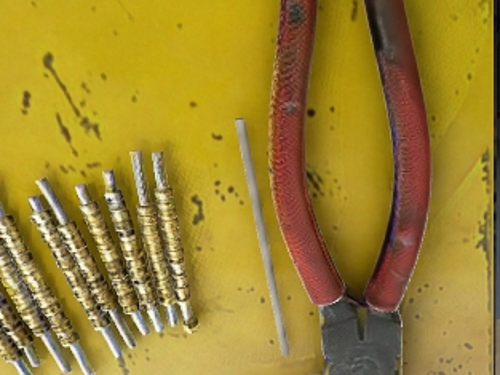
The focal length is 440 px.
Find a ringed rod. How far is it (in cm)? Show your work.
Pixel: (58, 243)
Opposite edges: (29, 196), (121, 354)
Size in pixels = √((121 − 29)² + (354 − 196)²) = 183 px
True size ≈ 7.1 cm
Depth = focal length × true size ÷ size in pixels = 440 × 7.1 ÷ 183 = 17.1 cm
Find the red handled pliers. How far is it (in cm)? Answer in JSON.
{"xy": [347, 351], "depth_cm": 17.3}
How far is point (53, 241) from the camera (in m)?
0.163
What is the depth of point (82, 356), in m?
0.183
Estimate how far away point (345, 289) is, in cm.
16.8
